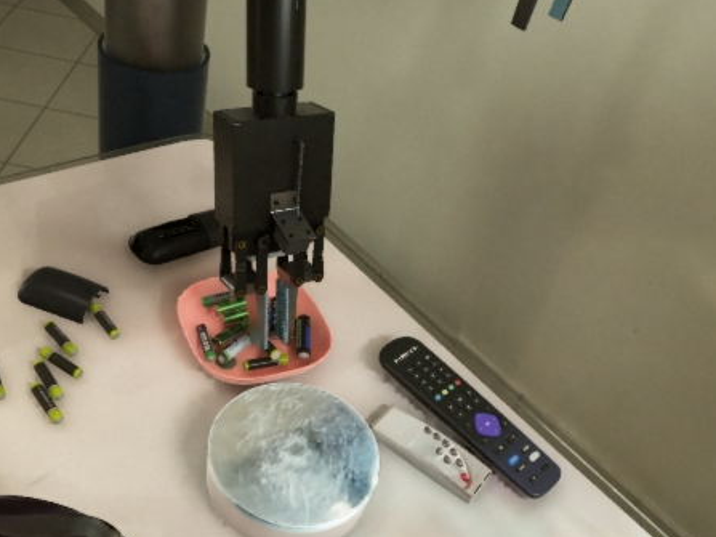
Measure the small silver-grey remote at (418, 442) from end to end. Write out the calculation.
True span ≈ 10.8 cm
Edges: (379, 415), (480, 487)
Apparent span = √((480 - 379)² + (487 - 415)²) = 124 px
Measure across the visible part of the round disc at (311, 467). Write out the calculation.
True span ≈ 13.9 cm
Edges: (206, 467), (379, 467)
Apparent span = 379 - 206 = 173 px
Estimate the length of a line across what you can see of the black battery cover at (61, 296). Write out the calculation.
True span ≈ 4.5 cm
Edges: (55, 314), (70, 272)
Apparent span = √((70 - 55)² + (314 - 272)²) = 45 px
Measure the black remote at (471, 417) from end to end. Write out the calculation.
True span ≈ 19.9 cm
Edges: (387, 343), (551, 488)
Apparent span = √((551 - 387)² + (488 - 343)²) = 219 px
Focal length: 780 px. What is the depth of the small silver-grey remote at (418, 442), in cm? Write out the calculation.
Distance = focal length · true span / apparent span = 780 · 10.8 / 124 = 67.9 cm
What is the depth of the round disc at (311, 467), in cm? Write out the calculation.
Distance = focal length · true span / apparent span = 780 · 13.9 / 173 = 62.7 cm
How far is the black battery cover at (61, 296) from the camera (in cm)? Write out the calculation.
Distance = focal length · true span / apparent span = 780 · 4.5 / 45 = 78.0 cm
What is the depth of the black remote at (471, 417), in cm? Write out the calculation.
Distance = focal length · true span / apparent span = 780 · 19.9 / 219 = 70.9 cm
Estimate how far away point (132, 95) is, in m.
1.078
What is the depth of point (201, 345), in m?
0.747
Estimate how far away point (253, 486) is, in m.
0.602
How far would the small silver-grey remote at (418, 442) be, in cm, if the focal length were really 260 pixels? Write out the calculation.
Distance = focal length · true span / apparent span = 260 · 10.8 / 124 = 22.6 cm
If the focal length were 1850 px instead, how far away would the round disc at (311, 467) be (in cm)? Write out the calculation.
Distance = focal length · true span / apparent span = 1850 · 13.9 / 173 = 148.6 cm
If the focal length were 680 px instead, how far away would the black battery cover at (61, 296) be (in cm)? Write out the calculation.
Distance = focal length · true span / apparent span = 680 · 4.5 / 45 = 68.0 cm
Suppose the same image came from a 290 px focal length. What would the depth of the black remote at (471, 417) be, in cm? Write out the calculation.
Distance = focal length · true span / apparent span = 290 · 19.9 / 219 = 26.4 cm
